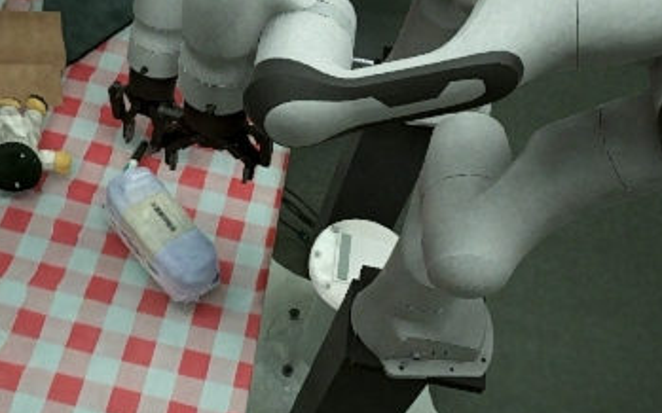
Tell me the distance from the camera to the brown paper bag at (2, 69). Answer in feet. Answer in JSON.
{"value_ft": 4.8}
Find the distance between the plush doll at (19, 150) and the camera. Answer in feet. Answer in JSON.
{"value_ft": 4.3}
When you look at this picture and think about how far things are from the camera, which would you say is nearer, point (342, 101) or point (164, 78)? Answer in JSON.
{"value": "point (342, 101)"}
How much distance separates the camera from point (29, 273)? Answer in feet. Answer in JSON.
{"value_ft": 4.2}
